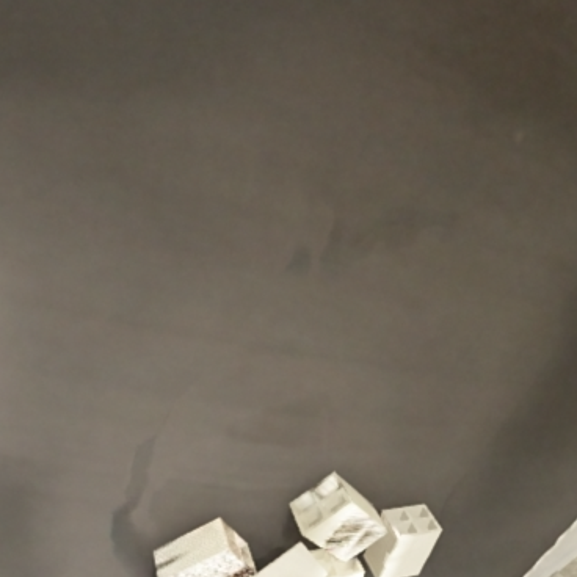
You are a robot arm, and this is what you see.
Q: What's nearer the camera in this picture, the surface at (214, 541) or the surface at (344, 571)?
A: The surface at (214, 541)
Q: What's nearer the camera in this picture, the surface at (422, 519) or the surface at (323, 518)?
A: The surface at (323, 518)
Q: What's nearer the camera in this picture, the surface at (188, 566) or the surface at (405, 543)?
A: The surface at (188, 566)
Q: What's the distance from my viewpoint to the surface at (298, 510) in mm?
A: ~160mm
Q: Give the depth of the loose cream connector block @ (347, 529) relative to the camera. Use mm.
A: ~154mm
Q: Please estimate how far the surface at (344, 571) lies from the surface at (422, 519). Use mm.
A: ~32mm
